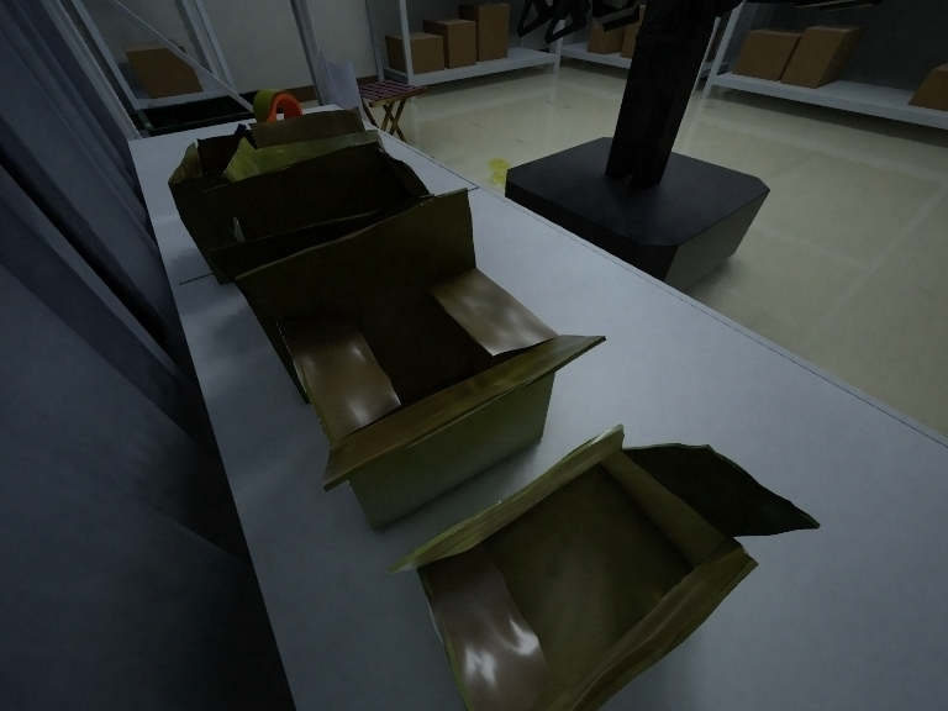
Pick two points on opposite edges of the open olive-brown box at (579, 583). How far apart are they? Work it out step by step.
Real span ≈ 15.9 cm
Edge pixels: (450, 665), (750, 475)
Span in the image = √((750 − 450)² + (665 − 475)²) = 355 px
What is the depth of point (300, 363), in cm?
21.3
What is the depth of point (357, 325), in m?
0.27
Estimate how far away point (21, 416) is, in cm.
23.8
